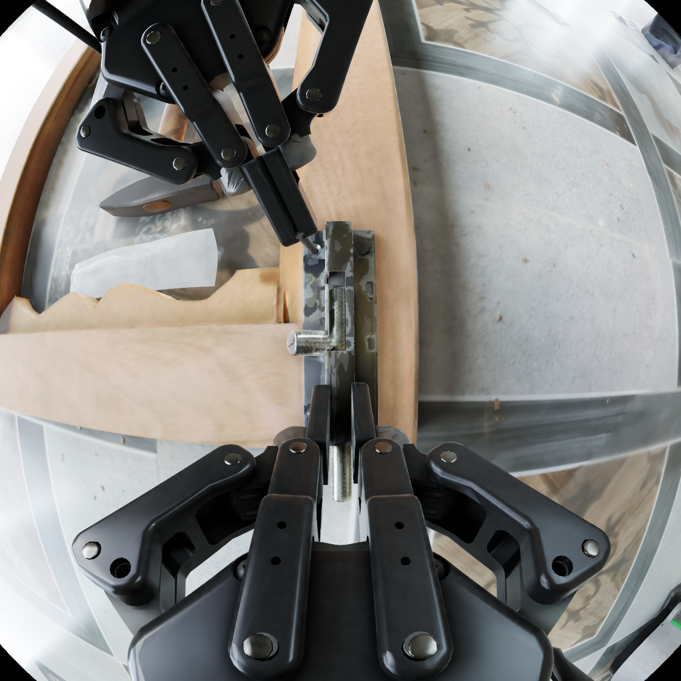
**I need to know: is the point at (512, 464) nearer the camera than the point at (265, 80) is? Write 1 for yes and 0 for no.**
0

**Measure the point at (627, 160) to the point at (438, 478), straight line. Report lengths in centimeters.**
34.8

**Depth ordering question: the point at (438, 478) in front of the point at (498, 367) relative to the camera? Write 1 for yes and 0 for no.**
1

